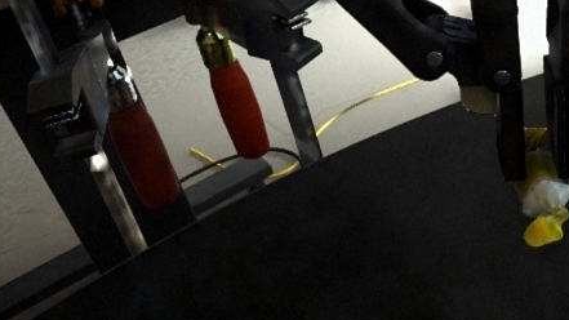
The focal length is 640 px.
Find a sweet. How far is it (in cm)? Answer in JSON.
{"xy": [542, 200], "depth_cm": 20.5}
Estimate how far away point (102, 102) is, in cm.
31.6
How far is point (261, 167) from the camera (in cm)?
143.3
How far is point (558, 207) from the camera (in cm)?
20.3
